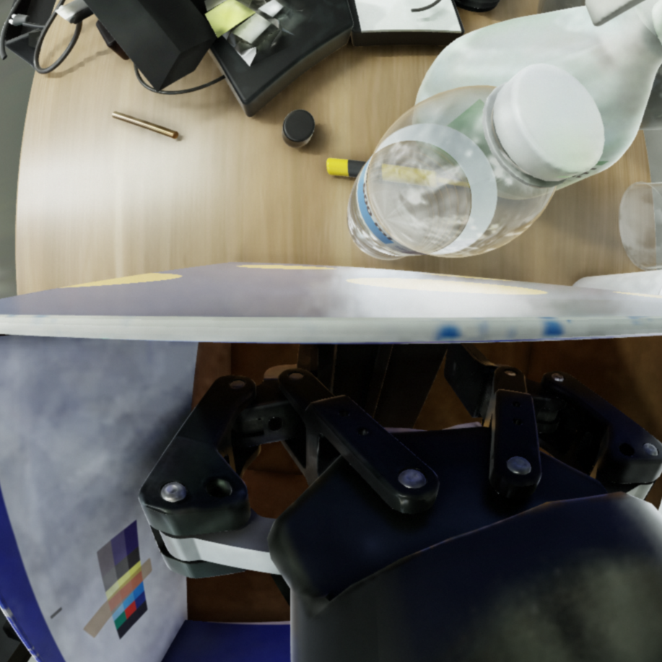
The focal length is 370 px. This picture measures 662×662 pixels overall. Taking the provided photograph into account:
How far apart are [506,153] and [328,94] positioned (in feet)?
0.716

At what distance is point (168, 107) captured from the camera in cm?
23.5

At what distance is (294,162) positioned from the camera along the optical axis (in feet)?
0.812

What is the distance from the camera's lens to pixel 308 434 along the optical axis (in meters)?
0.101

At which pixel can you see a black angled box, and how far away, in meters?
[268, 38], 0.199 meters

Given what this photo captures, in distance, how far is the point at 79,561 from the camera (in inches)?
2.53

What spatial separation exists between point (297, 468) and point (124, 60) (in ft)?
1.223

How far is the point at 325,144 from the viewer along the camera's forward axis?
0.806 ft

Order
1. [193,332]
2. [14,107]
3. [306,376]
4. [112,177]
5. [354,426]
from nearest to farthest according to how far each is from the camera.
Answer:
1. [193,332]
2. [354,426]
3. [306,376]
4. [112,177]
5. [14,107]

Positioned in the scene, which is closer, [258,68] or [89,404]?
[89,404]

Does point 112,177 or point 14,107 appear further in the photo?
point 14,107

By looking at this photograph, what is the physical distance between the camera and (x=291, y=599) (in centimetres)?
5.6

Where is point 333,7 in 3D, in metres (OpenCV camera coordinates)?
(0.001, -0.230, 0.197)

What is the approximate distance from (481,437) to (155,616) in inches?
5.05

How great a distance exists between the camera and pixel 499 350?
273 mm

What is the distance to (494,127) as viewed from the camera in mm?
71

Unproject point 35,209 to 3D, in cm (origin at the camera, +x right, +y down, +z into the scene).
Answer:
(-25.9, -10.0, 24.3)

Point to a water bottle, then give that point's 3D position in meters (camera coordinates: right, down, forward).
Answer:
(450,188), at (0.031, -0.036, 0.087)

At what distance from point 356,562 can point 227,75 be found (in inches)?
10.70
